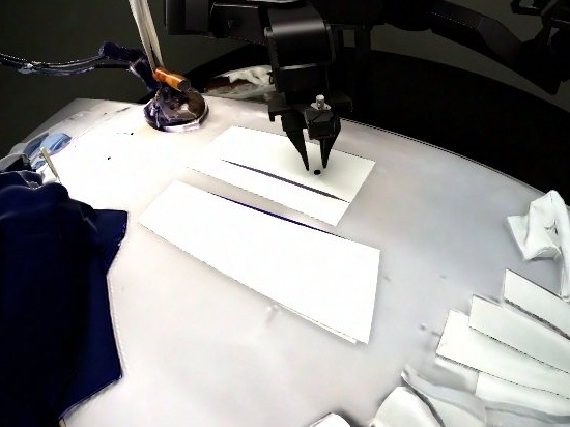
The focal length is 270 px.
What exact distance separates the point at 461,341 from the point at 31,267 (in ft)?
1.62

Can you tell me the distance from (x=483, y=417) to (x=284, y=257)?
10.21 inches

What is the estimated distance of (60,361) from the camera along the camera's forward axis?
209mm

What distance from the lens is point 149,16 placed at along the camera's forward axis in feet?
1.50

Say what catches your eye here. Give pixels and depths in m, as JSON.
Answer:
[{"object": "navy garment", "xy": [95, 376], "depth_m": 0.213}, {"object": "white fabric sheet", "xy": [251, 153], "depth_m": 0.446}, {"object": "iron", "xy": [190, 110], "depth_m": 0.551}, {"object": "white strip", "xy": [532, 335], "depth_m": 0.179}]

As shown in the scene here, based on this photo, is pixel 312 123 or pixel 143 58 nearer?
pixel 312 123

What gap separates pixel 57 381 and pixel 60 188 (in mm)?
315

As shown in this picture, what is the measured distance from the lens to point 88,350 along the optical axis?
0.23m

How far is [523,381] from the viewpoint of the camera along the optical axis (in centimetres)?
15.2

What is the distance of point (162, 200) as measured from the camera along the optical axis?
390mm

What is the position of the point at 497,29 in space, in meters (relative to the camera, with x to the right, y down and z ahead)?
(0.485, -0.412, 0.374)

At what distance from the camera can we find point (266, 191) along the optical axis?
376 mm

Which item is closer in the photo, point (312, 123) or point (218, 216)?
point (312, 123)

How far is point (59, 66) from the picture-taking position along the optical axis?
398 mm

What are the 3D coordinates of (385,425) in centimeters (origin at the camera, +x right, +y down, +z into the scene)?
(8.5, 17.3, 16.4)

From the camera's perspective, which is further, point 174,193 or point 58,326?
point 174,193

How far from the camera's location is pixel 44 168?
2.187ft

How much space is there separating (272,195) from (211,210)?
0.278 feet
